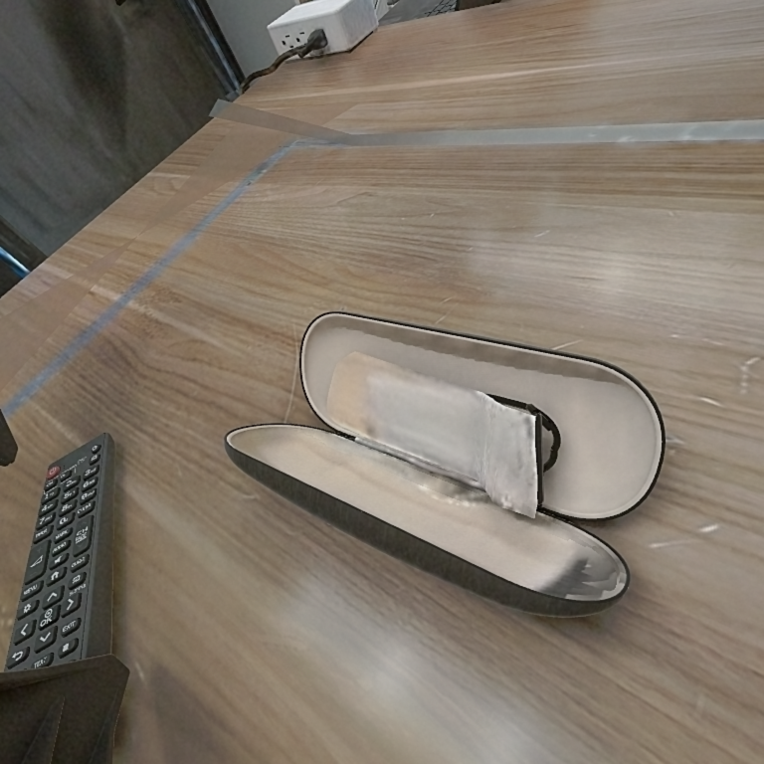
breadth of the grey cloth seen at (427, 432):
1.5 inches
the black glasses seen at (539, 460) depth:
6.4 inches
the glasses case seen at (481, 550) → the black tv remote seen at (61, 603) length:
7.7 inches
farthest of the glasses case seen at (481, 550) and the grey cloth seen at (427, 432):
the grey cloth
